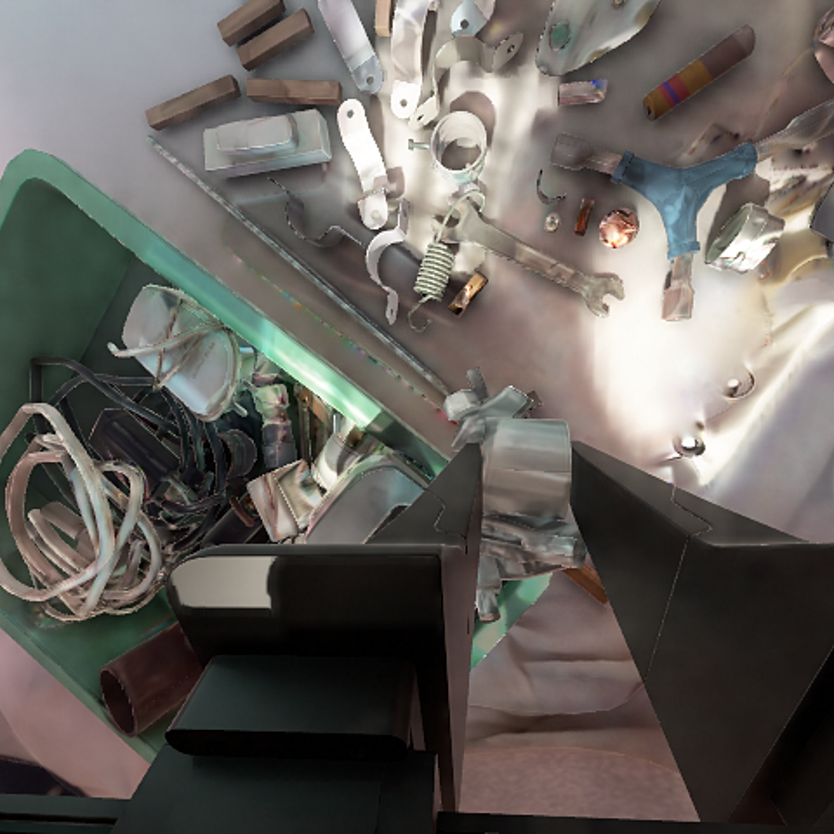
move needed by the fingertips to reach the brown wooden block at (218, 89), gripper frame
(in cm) left by 17.7 centimetres, up by 15.6 centimetres, forward by 20.0 centimetres
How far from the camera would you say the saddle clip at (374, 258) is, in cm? 23.8 centimetres
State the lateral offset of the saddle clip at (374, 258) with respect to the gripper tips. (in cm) left by 7.3 centimetres
